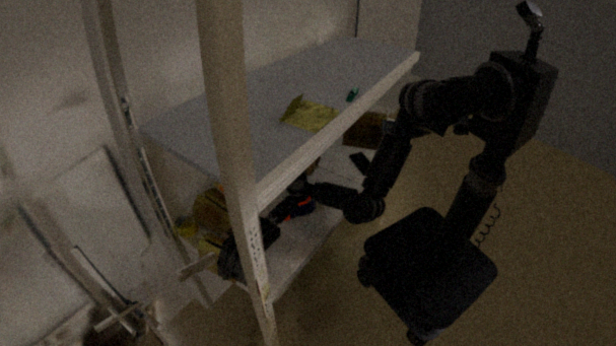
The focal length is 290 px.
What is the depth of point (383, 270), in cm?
127.8
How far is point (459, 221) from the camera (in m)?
1.03
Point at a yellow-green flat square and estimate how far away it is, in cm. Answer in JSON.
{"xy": [319, 113], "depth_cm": 81.6}
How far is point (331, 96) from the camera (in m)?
0.93
